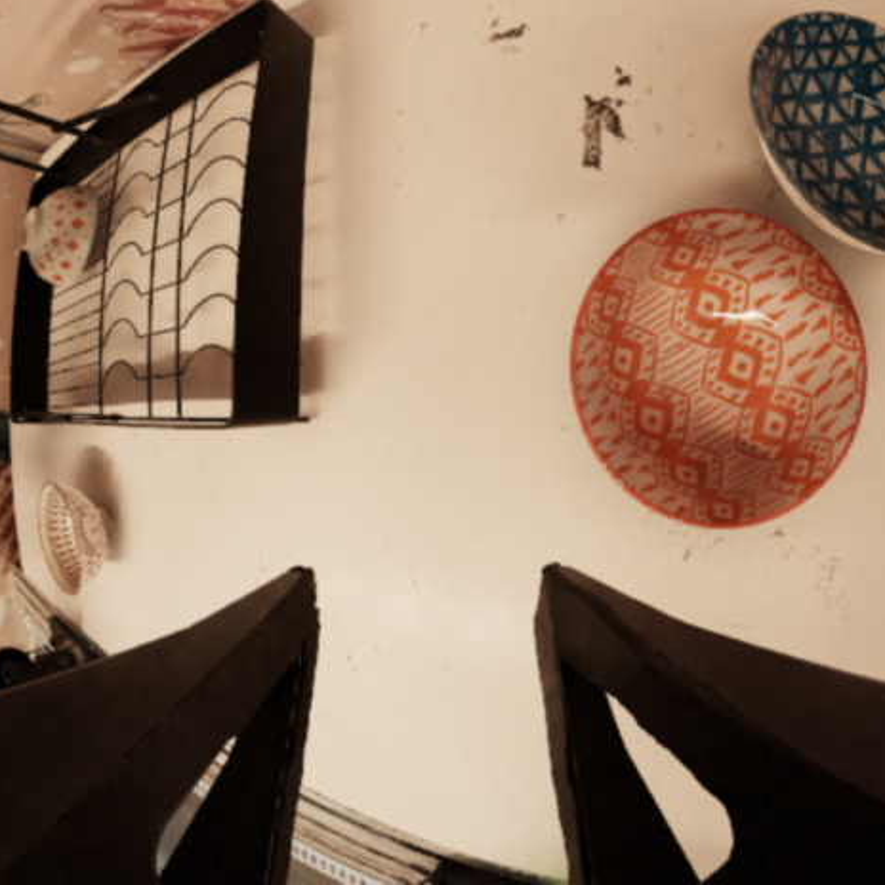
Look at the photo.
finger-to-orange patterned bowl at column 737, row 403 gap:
18cm
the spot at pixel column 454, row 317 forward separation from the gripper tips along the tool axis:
19cm
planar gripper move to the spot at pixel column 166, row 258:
21cm to the left; 7cm up
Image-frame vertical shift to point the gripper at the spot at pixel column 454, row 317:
Up
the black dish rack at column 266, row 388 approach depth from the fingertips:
17cm
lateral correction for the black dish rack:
Left
